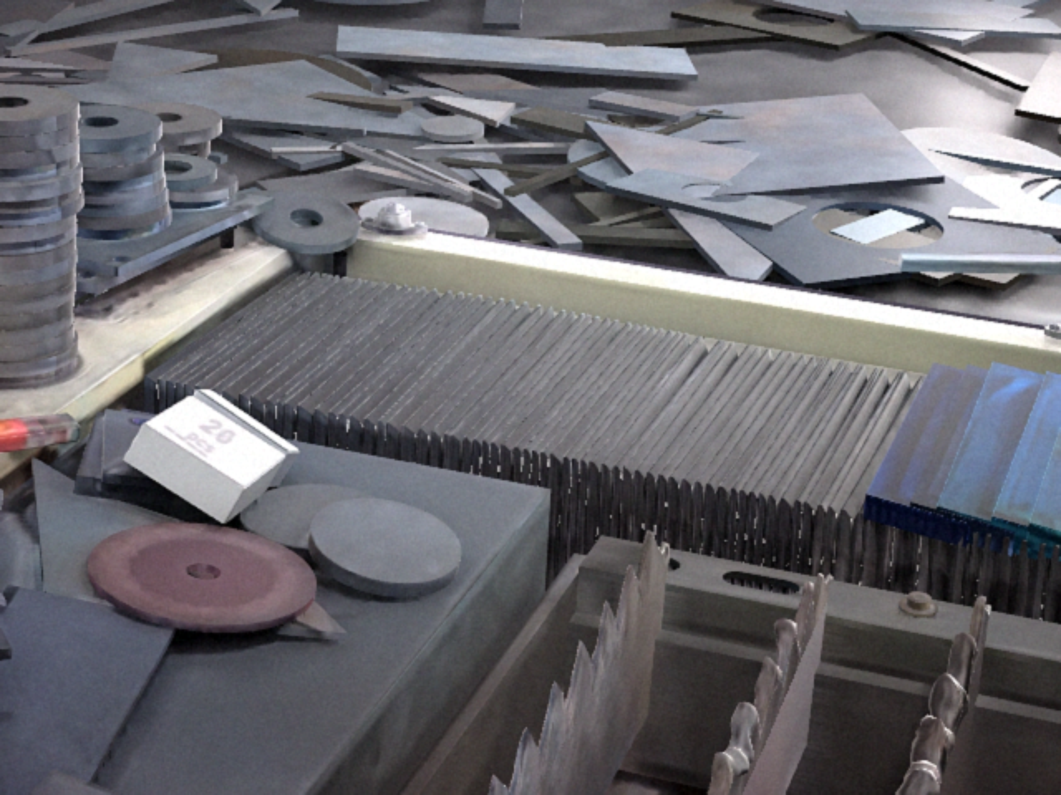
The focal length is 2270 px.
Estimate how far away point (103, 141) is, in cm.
133.2
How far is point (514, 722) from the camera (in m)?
1.107
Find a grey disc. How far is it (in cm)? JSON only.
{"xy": [410, 567], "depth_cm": 109.0}
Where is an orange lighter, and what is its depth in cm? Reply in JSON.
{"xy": [45, 433], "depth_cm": 116.6}
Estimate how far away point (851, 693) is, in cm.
113.5
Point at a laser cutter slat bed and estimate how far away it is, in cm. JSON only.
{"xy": [619, 674], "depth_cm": 109.0}
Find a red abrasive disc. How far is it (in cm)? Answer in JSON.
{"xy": [174, 597], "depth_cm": 103.4}
